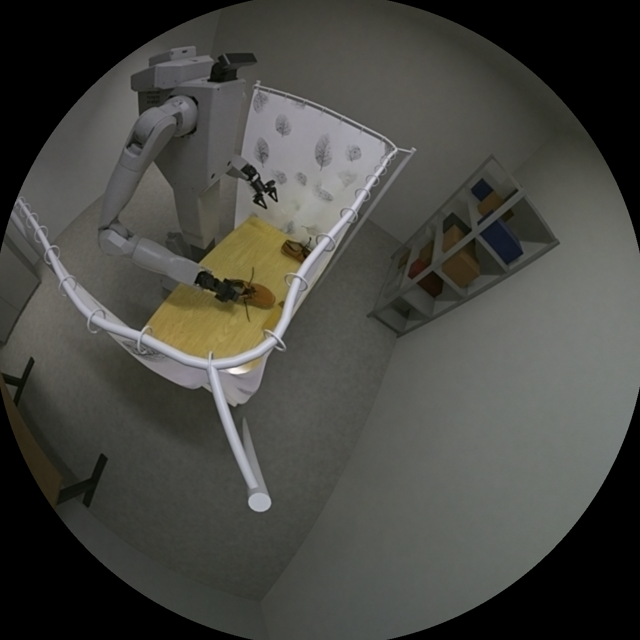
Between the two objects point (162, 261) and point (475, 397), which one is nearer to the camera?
point (162, 261)

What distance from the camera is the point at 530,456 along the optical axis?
0.475m

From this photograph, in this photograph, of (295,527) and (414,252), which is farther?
(414,252)

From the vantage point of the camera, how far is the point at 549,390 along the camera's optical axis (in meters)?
0.554

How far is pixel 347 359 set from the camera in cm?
200.8

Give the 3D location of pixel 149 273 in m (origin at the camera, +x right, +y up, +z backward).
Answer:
(-1.583, 0.434, -1.641)

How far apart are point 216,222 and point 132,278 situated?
1.276 m

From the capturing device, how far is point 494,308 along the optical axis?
3.779 feet

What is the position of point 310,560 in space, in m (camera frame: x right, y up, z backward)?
(-0.074, -1.813, -1.000)

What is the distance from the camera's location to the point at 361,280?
2407 mm

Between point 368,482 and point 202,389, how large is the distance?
1.394 meters

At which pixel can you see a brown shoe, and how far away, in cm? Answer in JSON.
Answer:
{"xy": [264, 293], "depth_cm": 105.5}

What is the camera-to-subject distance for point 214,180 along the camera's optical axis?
720 millimetres

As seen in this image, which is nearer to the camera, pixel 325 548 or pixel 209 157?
pixel 209 157

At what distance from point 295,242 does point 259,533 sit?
2193 mm

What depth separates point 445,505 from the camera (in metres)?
0.673

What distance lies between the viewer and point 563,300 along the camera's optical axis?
25.10 inches

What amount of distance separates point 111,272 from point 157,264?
167.8 cm
